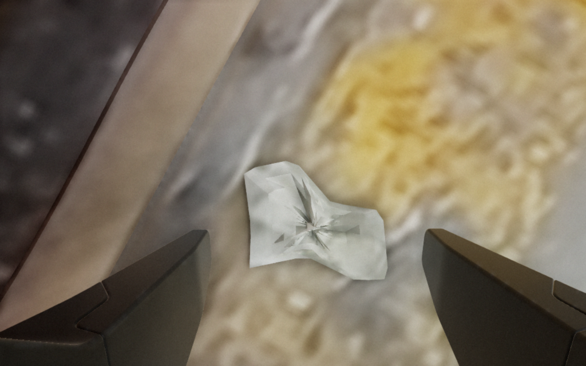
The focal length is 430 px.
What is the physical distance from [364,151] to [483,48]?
44 mm

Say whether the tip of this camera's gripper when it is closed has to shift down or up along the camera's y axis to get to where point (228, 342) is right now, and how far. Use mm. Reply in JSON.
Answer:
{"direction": "down", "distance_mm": 28}

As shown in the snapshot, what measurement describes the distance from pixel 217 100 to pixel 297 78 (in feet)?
0.075

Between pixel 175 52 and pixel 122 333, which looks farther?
pixel 175 52

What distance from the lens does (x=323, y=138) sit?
0.119m

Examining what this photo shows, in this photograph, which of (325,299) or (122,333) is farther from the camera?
(325,299)

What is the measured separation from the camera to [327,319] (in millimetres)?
120

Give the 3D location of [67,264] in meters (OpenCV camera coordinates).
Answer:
(-0.058, 0.021, 0.110)

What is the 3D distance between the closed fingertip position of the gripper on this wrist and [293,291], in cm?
1.7

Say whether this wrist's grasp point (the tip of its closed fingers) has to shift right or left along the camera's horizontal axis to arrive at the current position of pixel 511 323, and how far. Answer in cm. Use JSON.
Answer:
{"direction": "right", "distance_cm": 3.1}

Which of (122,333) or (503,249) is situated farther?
(503,249)

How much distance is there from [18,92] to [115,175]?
37 mm

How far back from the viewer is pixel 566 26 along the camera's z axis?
0.118 m

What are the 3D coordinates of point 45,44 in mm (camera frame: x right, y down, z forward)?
(-67, -37, 115)

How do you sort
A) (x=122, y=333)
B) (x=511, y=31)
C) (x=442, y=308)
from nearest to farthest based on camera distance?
(x=122, y=333), (x=442, y=308), (x=511, y=31)

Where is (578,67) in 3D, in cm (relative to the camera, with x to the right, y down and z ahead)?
(7.9, -3.2, 11.8)

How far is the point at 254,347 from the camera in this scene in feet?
0.395

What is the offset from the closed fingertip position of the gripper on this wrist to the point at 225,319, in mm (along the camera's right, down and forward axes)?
(-25, 22, 9)

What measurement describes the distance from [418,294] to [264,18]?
88 millimetres

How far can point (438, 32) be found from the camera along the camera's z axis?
0.387 ft

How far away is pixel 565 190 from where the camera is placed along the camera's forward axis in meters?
0.119

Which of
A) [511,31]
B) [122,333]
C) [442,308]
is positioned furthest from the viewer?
[511,31]

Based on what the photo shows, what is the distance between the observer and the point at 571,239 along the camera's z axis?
0.392 feet

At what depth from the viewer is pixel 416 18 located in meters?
0.118

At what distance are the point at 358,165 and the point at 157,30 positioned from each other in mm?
62

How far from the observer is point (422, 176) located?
4.69 inches
